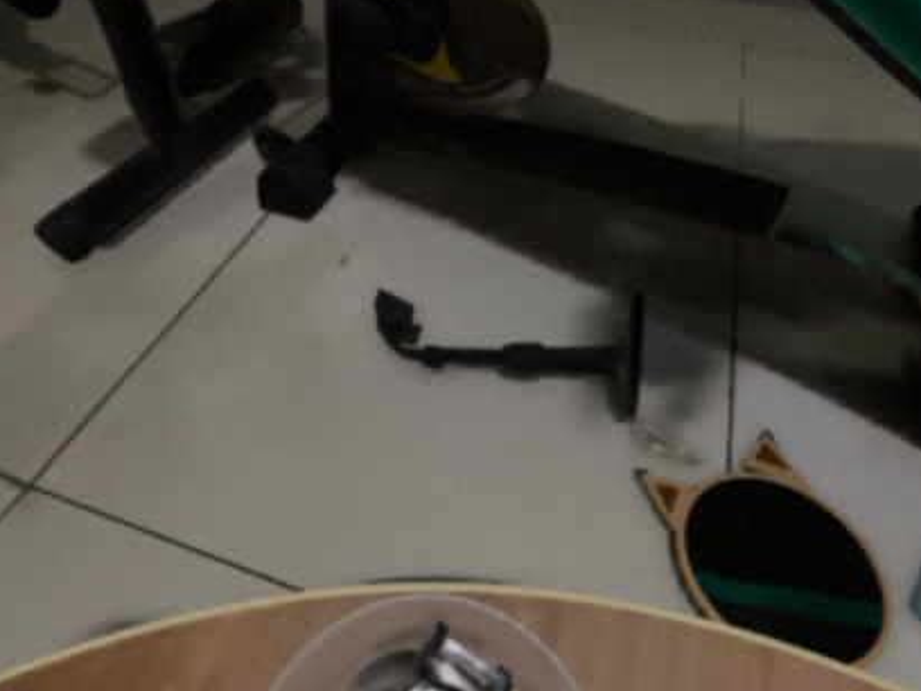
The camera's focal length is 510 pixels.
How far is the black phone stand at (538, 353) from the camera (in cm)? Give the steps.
Real size ≈ 24.2 cm
Edges: (397, 352), (640, 354)
Size in the image = √((640 - 397)² + (354 - 352)²) = 243 px
Depth = focal length · real size / size in the image = 510 · 24.2 / 243 = 50.8 cm
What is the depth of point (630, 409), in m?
0.459
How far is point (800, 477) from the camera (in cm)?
45.7
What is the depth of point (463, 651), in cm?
8.6
